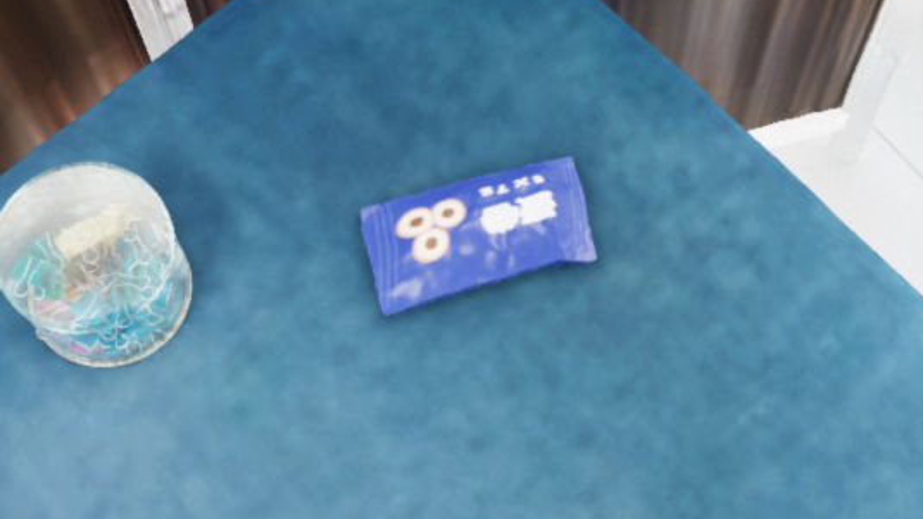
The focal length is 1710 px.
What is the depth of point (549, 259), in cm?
93.5
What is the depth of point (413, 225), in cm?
93.4
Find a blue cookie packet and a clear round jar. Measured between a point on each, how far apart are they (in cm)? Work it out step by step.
Blue cookie packet: pixel (501, 206), depth ≈ 93.7 cm
Clear round jar: pixel (131, 349), depth ≈ 90.3 cm
Gap across the image ≈ 20.9 cm
Depth gap = 93.7 − 90.3 = 3.4 cm
Distance = √(gap across the image² + depth gap²) = √(20.9² + 3.4²) = 21.2 cm
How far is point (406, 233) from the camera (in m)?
0.932
